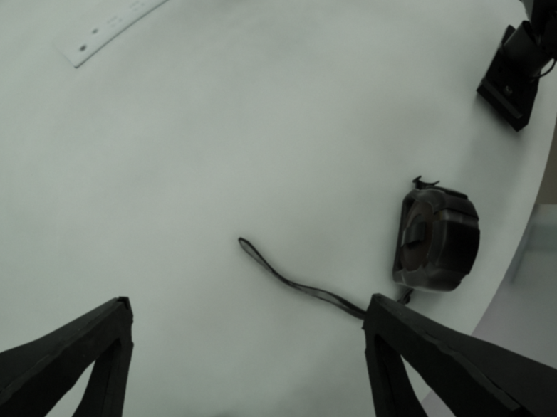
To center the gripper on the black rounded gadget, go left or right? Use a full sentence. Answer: To grasp the black rounded gadget, the jaws have to slide right.
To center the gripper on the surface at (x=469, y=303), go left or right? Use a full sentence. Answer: To grasp the surface at (x=469, y=303), the jaws have to slide right.
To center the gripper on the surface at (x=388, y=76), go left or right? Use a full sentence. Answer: To grasp the surface at (x=388, y=76), the jaws have to slide right.
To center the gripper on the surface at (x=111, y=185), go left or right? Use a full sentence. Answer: To grasp the surface at (x=111, y=185), the jaws have to slide left.
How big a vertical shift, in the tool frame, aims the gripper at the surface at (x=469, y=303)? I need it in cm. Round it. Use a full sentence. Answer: In end-effector coordinates, the vertical delta from the gripper's pointing axis to the surface at (x=469, y=303) is 13 centimeters down.
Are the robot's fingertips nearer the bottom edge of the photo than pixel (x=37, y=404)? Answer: No.
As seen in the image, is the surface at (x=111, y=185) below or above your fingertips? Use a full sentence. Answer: The surface at (x=111, y=185) appears above the fingertips in the image.
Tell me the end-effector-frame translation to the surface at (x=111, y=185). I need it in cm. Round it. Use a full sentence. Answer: Using the gripper's own axes, the move from the fingertips to the surface at (x=111, y=185) is 14 centimeters left, 3 centimeters down and 21 centimeters forward.
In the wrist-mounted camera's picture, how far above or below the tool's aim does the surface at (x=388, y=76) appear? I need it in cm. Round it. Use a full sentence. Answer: The vertical component of the surface at (x=388, y=76)'s offset from the gripper axis, in the wrist image, is 8 centimeters up.
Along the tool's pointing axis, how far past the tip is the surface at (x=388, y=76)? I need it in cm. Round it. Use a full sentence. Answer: Moving straight along its axis, the tool tip reaches the level of the surface at (x=388, y=76) after 28 centimeters.
